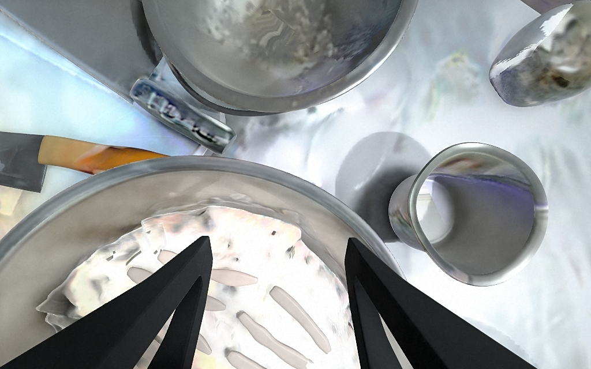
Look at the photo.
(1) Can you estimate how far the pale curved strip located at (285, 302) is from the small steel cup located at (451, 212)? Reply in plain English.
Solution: Estimated: 22.6 cm.
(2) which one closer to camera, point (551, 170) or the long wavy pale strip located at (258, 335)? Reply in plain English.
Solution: The long wavy pale strip located at (258, 335) is closer to the camera.
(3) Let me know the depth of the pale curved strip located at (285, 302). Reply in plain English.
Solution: Somewhere near 25.8 cm.
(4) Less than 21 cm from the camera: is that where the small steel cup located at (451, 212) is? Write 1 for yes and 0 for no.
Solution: 0
